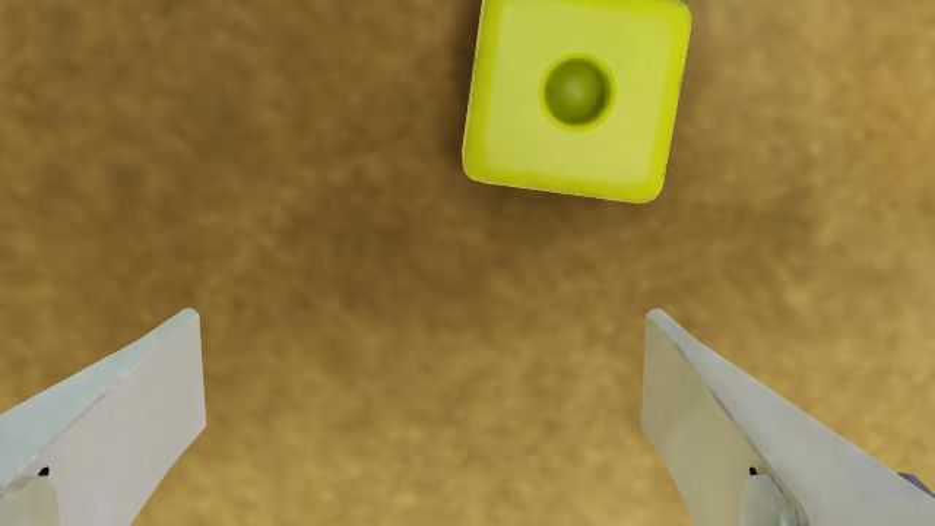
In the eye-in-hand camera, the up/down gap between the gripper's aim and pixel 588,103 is 1.4 in up.
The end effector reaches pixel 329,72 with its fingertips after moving 0.8 in to the left, 1.6 in up and 2.4 in forward.
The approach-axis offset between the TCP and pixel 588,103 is 1.4 in.
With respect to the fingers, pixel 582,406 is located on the right.
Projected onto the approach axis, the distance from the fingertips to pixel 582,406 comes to 2.4 in.
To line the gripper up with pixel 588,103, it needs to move 1.1 in to the right.
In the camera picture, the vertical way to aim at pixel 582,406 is down.
